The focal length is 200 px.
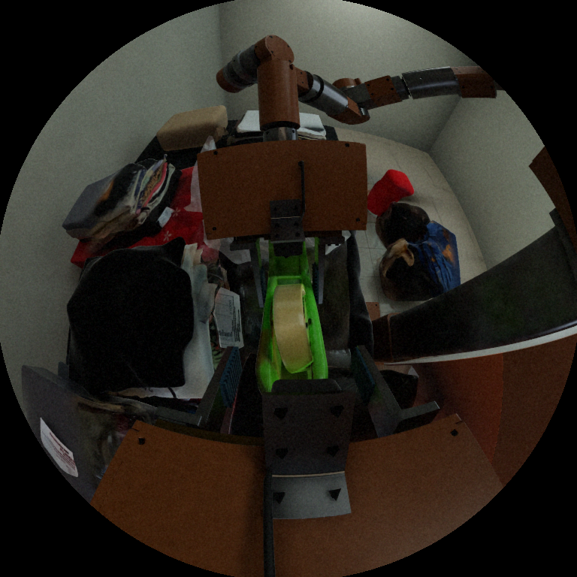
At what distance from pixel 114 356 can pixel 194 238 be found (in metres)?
0.292

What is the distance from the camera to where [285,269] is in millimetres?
252

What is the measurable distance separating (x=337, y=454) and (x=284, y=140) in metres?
0.208

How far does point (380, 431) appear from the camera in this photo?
0.087 metres

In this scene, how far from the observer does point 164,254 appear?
254mm

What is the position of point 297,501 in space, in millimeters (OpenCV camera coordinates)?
(3, 67, 38)

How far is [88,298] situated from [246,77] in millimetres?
353

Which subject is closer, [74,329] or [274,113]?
[274,113]

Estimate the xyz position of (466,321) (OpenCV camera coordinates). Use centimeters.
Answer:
(30.3, 5.7, 24.6)

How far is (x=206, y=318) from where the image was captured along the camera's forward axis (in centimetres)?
26.9

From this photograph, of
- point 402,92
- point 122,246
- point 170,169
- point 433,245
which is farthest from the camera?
point 433,245

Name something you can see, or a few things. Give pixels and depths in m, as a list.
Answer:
- black folded garment (111, 315): 0.189 m
- blue cloth (441, 268): 1.051 m

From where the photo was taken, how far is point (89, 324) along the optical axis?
0.605ft

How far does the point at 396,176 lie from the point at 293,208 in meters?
1.728

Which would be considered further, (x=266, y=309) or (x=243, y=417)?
(x=243, y=417)

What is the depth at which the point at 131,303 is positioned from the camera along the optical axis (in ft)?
0.588

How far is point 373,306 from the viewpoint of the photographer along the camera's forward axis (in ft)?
3.946

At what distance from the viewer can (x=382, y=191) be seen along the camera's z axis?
5.153 ft
